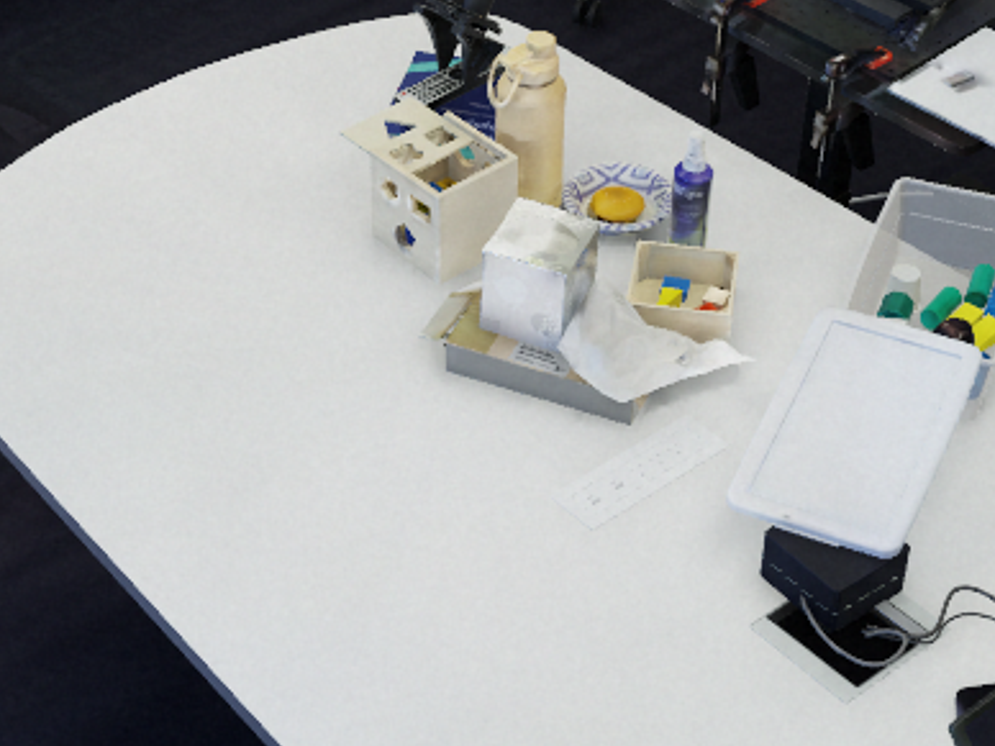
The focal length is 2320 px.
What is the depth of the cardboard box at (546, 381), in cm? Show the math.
Physical size ≈ 26.7 cm
Edge pixels: (435, 311), (608, 420)
Size in the image = √((608 − 435)² + (420 − 311)²) = 204 px
Depth = focal length × physical size / size in the image = 2320 × 26.7 / 204 = 303.6 cm
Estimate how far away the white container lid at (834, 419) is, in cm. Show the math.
Physical size ≈ 20.8 cm
Edge pixels: (774, 394), (941, 465)
Size in the image = √((941 − 774)² + (465 − 394)²) = 181 px
Depth = focal length × physical size / size in the image = 2320 × 20.8 / 181 = 266.6 cm
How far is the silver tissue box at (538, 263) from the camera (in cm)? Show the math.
Physical size ≈ 17.1 cm
Edge pixels: (515, 340), (556, 207)
Size in the image = √((556 − 515)² + (340 − 207)²) = 139 px
Depth = focal length × physical size / size in the image = 2320 × 17.1 / 139 = 285.4 cm
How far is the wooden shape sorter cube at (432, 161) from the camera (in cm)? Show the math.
Physical size ≈ 19.5 cm
Edge pixels: (379, 241), (461, 119)
Size in the image = √((461 − 379)² + (241 − 119)²) = 147 px
Depth = focal length × physical size / size in the image = 2320 × 19.5 / 147 = 307.8 cm
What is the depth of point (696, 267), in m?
2.996
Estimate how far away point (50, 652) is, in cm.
356.6
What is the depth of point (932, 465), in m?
2.607
